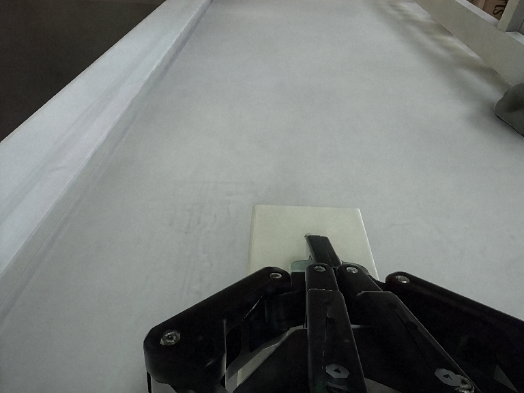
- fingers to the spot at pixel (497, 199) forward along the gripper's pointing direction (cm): 7.5
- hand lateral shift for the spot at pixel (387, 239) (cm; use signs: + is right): +5.6
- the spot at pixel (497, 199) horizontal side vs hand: right
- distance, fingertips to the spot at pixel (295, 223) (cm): 3.9
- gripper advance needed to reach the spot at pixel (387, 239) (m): 0.035
